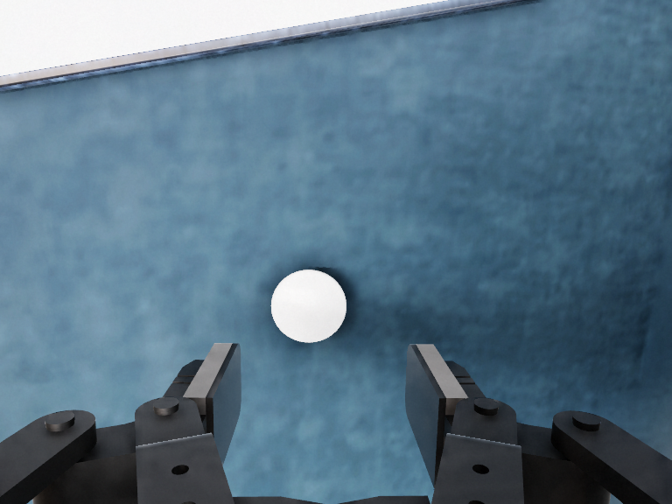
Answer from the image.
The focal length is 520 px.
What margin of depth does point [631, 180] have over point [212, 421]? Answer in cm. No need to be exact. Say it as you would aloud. Nine centimetres.
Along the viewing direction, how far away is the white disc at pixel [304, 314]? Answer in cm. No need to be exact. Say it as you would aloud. Nineteen centimetres.
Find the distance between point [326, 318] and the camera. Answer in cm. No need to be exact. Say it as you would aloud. Twenty centimetres.
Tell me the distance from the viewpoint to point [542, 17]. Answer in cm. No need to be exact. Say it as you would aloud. Nineteen centimetres.
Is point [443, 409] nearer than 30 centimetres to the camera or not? Yes.
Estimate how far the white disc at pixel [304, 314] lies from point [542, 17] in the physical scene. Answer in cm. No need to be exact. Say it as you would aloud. Fourteen centimetres.
